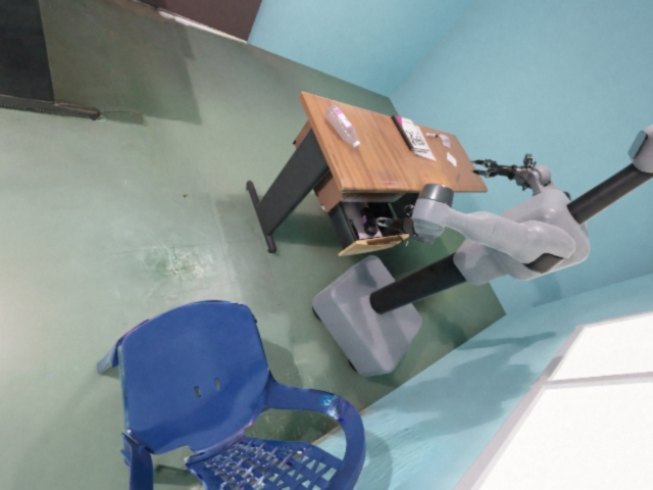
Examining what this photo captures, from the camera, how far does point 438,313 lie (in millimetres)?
2233

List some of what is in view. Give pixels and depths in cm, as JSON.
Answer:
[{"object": "open desk drawer", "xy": [344, 234], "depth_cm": 126.6}, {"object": "blue plastic chair", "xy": [182, 364], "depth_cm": 81.3}, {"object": "clear plastic bottle", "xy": [345, 127], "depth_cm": 116.0}]

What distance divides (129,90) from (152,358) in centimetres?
155.0

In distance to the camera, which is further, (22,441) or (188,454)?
(188,454)

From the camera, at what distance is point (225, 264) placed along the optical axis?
1.445m

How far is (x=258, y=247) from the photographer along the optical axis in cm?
159.7

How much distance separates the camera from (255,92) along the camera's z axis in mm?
2197

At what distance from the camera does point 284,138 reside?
84.36 inches

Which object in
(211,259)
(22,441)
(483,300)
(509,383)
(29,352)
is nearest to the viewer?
(22,441)

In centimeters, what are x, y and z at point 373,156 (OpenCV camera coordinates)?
(21.4, -39.8, 129.0)

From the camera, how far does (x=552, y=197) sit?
91.8 centimetres

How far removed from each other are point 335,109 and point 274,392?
41.58 inches

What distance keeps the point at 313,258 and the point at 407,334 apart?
0.697 meters

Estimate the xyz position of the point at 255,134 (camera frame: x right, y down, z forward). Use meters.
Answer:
(-0.494, -0.771, 1.990)

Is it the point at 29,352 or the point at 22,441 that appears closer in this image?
the point at 22,441

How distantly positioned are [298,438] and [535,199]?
4.440 feet

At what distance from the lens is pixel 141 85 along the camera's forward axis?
1644mm

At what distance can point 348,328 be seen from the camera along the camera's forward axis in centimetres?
143.2
